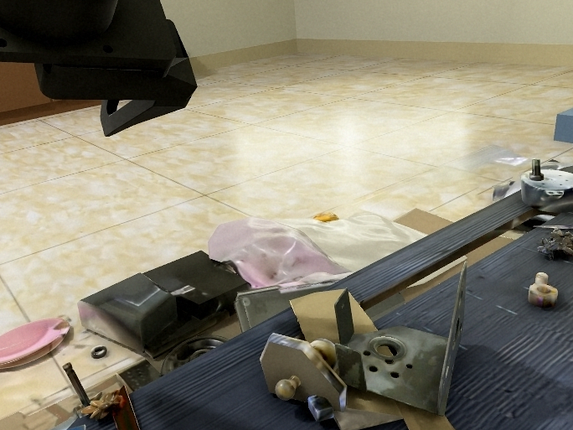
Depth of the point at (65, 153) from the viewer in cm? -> It's 177.2 centimeters away.
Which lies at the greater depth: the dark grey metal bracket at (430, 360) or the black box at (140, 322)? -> The black box is the farther one.
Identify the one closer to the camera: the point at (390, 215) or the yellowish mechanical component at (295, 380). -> The yellowish mechanical component at (295, 380) is closer to the camera.
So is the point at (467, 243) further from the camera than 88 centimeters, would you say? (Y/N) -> N.
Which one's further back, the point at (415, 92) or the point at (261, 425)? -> The point at (415, 92) is deeper.
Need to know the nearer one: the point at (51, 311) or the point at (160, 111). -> The point at (160, 111), it seems.
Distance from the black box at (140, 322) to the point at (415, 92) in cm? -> Close to 173.8 centimeters.
